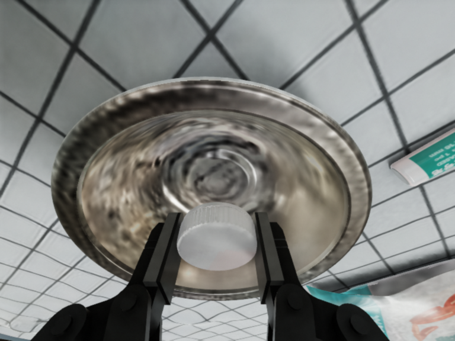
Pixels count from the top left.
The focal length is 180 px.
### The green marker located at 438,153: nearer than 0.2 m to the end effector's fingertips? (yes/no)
Yes

